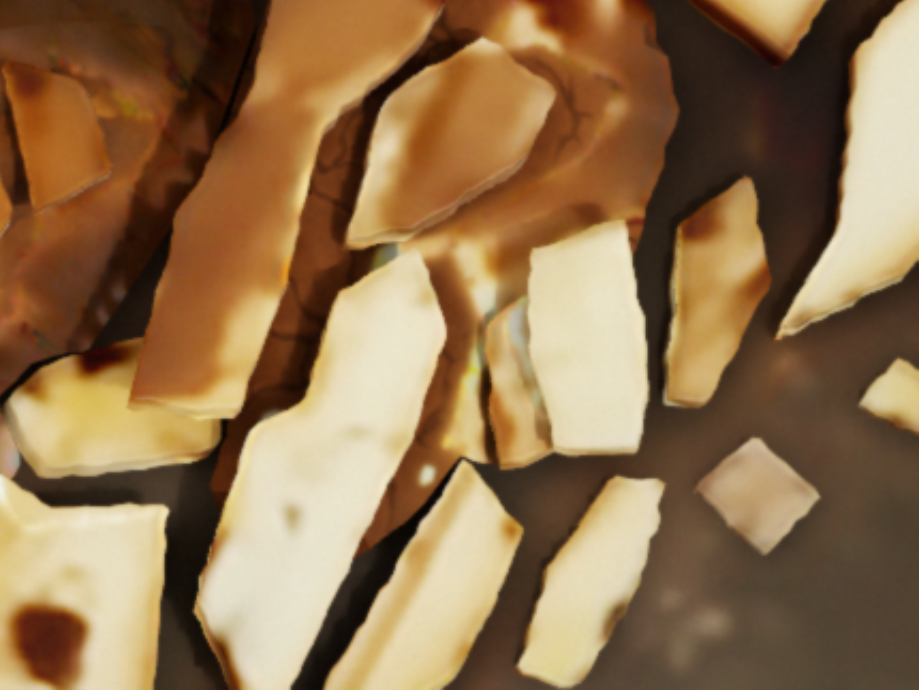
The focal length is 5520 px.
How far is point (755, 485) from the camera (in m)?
1.181
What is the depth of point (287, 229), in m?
1.162
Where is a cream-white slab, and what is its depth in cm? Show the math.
Location: (357, 402)
Edge pixels: (220, 664), (421, 250)
Span in the image = √((421 - 220)² + (664 - 250)²) = 460 px
True span ≈ 9.8 cm
Distance = focal length × true span / span in the image = 5520 × 9.8 / 460 = 117.6 cm
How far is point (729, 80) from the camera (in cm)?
121.4
